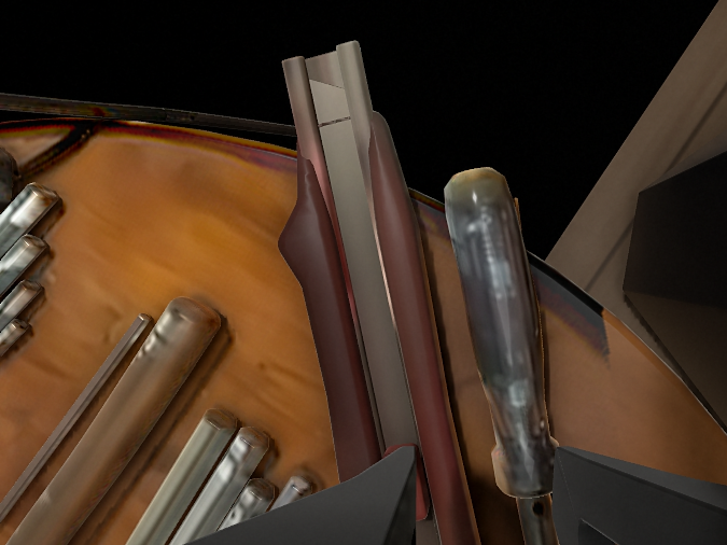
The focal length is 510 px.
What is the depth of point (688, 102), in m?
0.48
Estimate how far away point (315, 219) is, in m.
0.13
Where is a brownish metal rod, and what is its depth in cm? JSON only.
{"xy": [56, 516], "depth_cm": 14.3}
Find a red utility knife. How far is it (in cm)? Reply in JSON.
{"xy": [363, 352], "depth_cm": 13.3}
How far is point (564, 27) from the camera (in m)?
0.48
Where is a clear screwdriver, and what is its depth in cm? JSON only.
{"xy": [529, 453], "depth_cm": 12.3}
